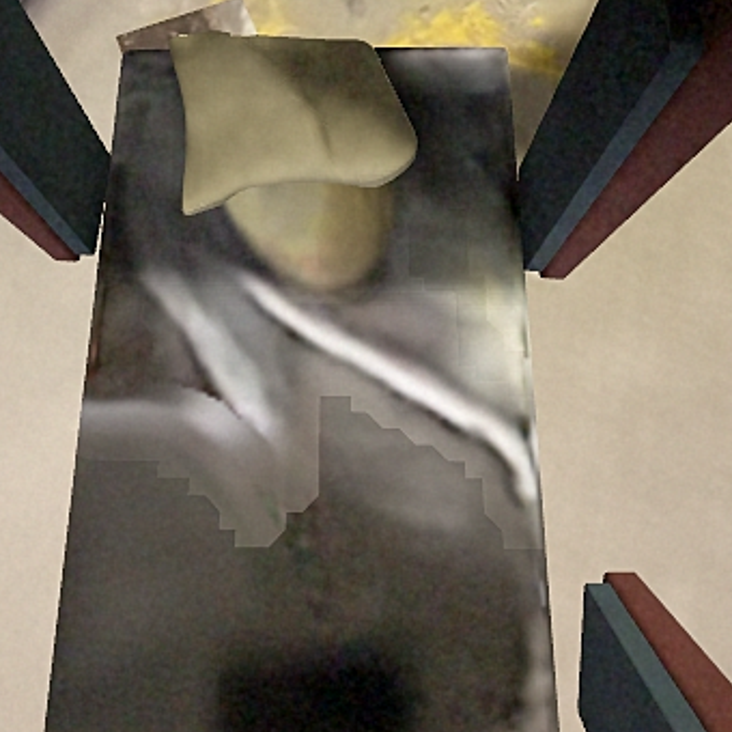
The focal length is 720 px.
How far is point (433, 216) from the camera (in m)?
0.126
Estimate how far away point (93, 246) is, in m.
0.124
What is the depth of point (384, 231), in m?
0.124
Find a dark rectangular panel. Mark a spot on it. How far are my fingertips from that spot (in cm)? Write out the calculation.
Where the fingertips would meet: pixel (291, 586), depth ≈ 11.1 cm
Dark rectangular panel: pixel (352, 435), depth ≈ 11.4 cm
Ahead = object depth − fingertip depth = 11.4 − 11.1 = 0.3 cm
Right of the fingertips ≈ 0.9 cm
Down from the fingertips ≈ -2.2 cm
Distance = √(ahead² + right² + down²) = √(0.3² + 0.9² + (-2.2)²) = 2.4 cm
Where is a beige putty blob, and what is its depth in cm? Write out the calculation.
Pixel: (235, 108)
Edges: (185, 124), (395, 93)
Apparent size = √((395 − 185)² + (124 − 93)²) = 212 px
Real size ≈ 3.7 cm
Depth = focal length × real size ÷ apparent size = 720 × 3.7 ÷ 212 = 12.6 cm
